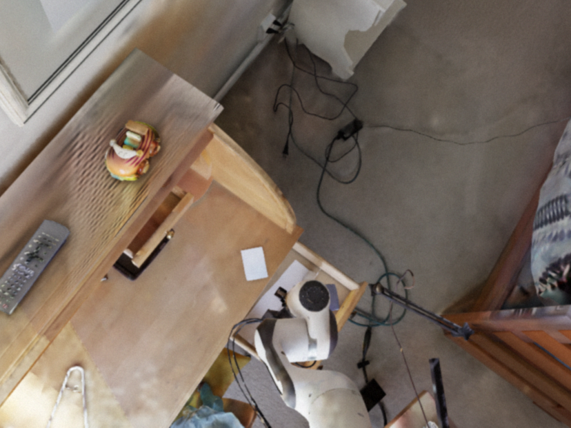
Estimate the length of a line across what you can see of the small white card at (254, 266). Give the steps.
Real size ≈ 8.5 cm
Edges: (251, 248), (257, 279)
Size in pixels = √((257 − 251)² + (279 − 248)²) = 32 px
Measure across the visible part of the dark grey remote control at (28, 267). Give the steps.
Real size ≈ 5.7 cm
Edges: (15, 258), (39, 275)
Size in pixels = √((39 − 15)² + (275 − 258)²) = 29 px
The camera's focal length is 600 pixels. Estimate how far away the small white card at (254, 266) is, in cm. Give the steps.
Depth = focal length × real size ÷ size in pixels = 600 × 8.5 ÷ 32 = 159.4 cm
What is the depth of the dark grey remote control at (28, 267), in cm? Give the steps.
Depth = focal length × real size ÷ size in pixels = 600 × 5.7 ÷ 29 = 117.9 cm
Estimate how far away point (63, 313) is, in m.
1.223
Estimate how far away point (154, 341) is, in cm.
157.9
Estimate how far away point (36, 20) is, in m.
0.983
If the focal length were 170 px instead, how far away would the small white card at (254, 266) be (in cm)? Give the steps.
Depth = focal length × real size ÷ size in pixels = 170 × 8.5 ÷ 32 = 45.2 cm
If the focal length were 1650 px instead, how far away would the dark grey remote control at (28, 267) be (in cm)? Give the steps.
Depth = focal length × real size ÷ size in pixels = 1650 × 5.7 ÷ 29 = 324.3 cm
